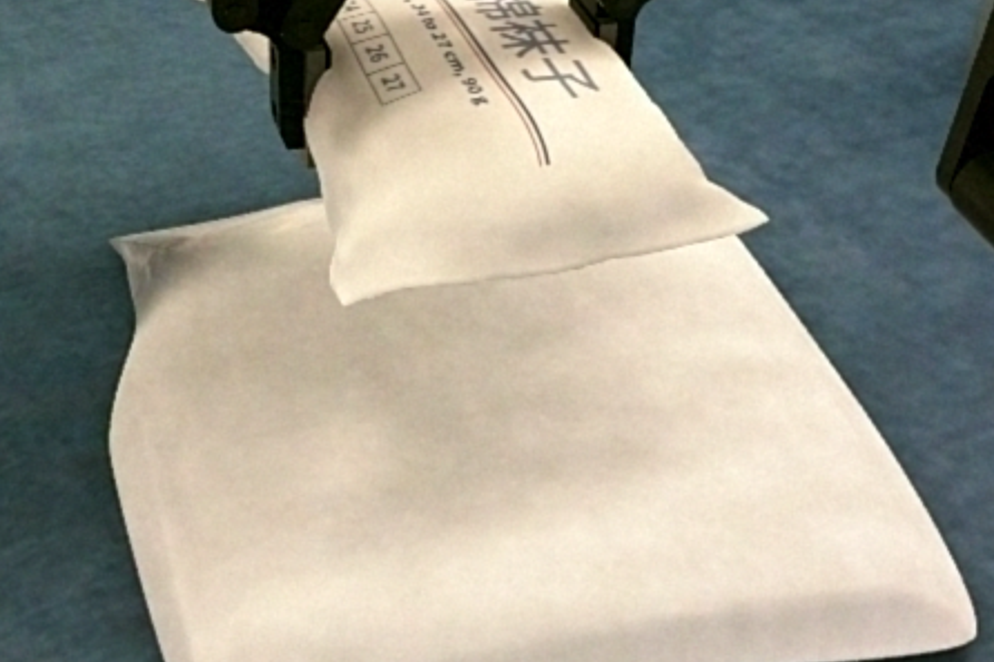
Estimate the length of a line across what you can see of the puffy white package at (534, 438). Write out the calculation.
Physical size ≈ 21.1 cm
Endpoints: (120, 501), (849, 391)
Size in the image = √((849 - 120)² + (501 - 391)²) = 737 px
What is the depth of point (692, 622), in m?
0.418
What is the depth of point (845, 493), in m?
0.453
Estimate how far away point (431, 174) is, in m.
0.414
